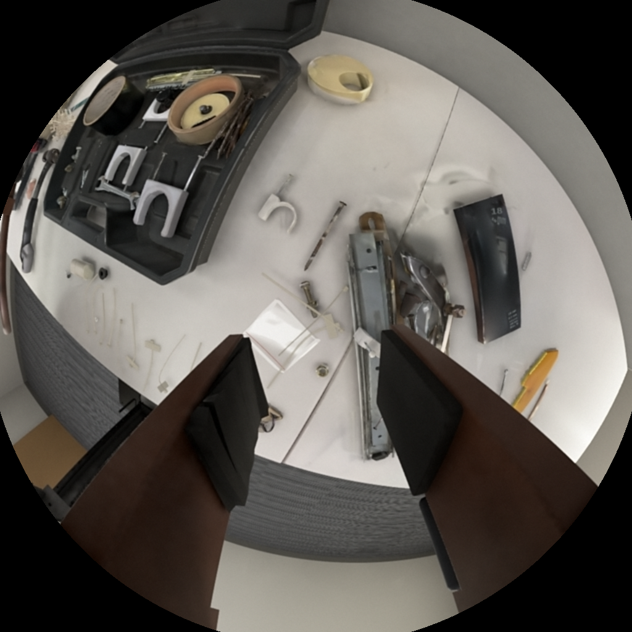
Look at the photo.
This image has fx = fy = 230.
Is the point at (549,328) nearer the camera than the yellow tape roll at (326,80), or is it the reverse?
yellow tape roll at (326,80)
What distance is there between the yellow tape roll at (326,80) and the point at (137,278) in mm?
309
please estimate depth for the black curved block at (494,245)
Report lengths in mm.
191
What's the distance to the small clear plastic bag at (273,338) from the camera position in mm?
227
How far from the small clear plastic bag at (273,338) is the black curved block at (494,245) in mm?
266
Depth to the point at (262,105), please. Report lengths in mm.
131
